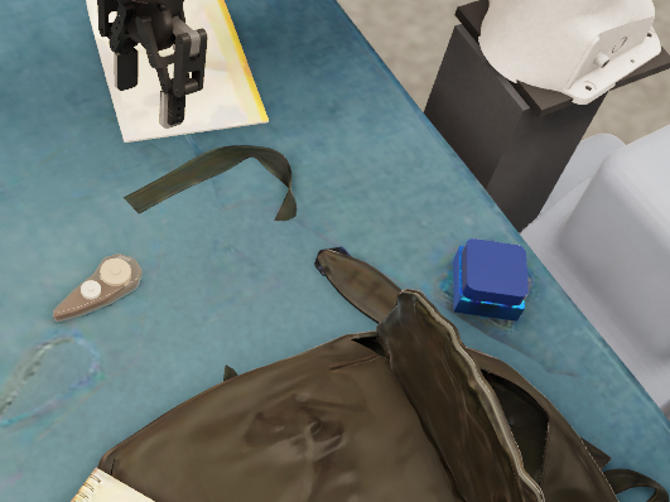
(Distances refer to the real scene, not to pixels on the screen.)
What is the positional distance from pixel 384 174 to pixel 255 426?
329 mm

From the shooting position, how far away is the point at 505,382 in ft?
3.249

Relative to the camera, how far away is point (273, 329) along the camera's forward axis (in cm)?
98.1

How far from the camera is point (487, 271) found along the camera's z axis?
3.305 feet

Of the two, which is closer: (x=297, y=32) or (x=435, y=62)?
(x=297, y=32)

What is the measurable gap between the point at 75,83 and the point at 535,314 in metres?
0.524

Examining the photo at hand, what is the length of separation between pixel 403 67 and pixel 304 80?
1.161 meters

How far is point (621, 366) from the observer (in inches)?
40.32

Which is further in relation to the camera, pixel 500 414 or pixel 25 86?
pixel 25 86

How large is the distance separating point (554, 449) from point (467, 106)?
49.1cm

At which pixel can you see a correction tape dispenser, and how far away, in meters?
[117, 273], 0.968 meters

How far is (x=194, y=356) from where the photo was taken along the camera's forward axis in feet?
3.122

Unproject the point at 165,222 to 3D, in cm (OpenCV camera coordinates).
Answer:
(-16.3, -2.7, 102.6)

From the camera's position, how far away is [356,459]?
34.66 inches

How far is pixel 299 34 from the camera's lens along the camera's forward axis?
47.14 inches

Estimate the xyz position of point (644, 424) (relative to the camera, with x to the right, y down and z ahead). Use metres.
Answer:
(0.287, 0.161, 0.993)

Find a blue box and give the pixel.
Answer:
(501,265)

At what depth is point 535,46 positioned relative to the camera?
1.169 m

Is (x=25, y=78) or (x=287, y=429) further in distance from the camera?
(x=25, y=78)
